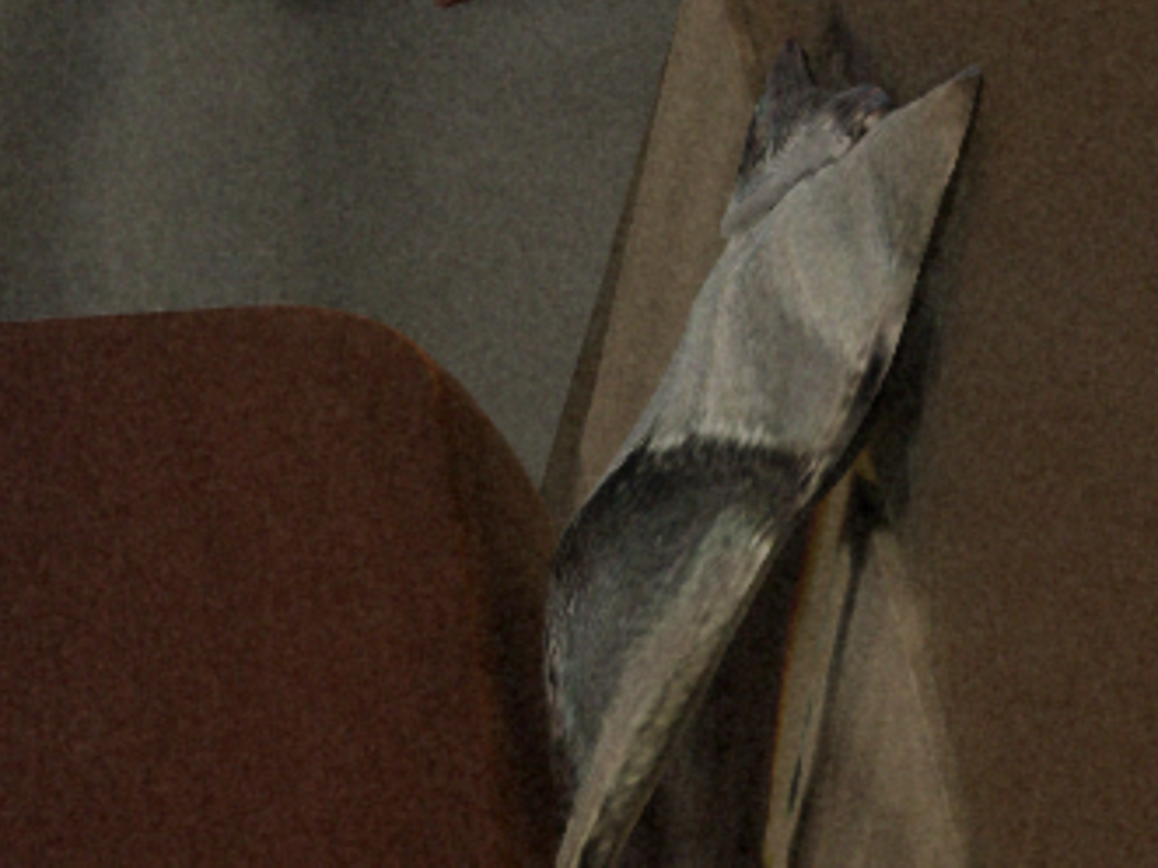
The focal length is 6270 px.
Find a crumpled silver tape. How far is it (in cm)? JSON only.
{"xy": [732, 428], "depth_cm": 41.1}
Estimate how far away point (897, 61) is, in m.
0.417
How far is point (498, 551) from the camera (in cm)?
43.1
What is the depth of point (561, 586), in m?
0.425
